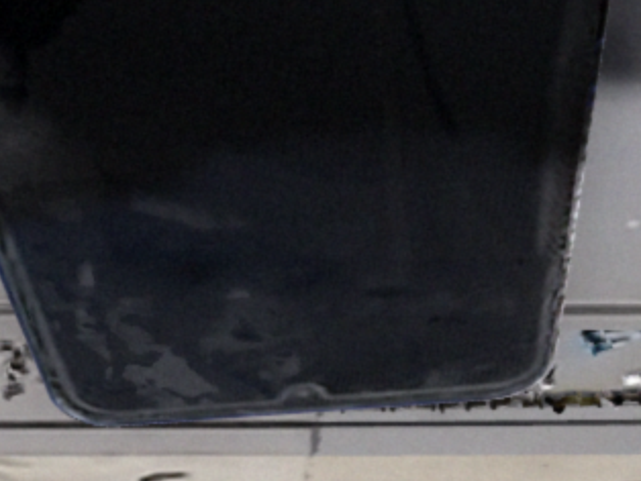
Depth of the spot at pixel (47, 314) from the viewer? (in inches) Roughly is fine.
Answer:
6 inches
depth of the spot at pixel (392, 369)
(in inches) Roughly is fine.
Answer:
7 inches
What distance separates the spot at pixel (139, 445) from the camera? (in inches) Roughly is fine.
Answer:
8 inches
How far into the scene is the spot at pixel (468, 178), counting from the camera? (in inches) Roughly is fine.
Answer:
5 inches
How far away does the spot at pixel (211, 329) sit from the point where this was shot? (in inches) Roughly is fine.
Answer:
6 inches
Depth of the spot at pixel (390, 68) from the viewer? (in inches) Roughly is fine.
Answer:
5 inches
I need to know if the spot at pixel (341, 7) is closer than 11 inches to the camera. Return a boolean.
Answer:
true
